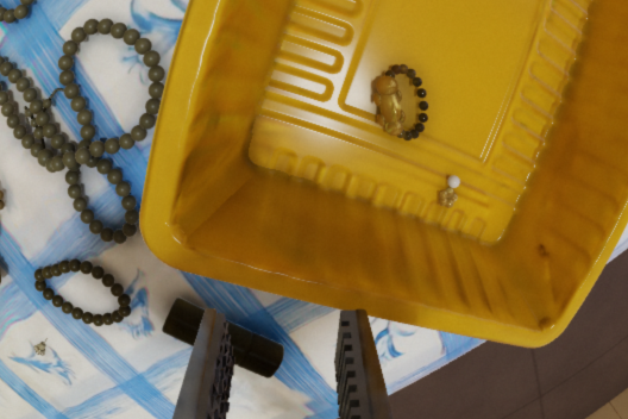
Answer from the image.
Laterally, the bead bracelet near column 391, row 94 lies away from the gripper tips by 5 cm to the right.
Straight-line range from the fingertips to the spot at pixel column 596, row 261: 16 cm.
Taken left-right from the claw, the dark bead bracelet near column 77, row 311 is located 14 cm to the left.
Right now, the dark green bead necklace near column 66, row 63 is 17 cm from the gripper tips.
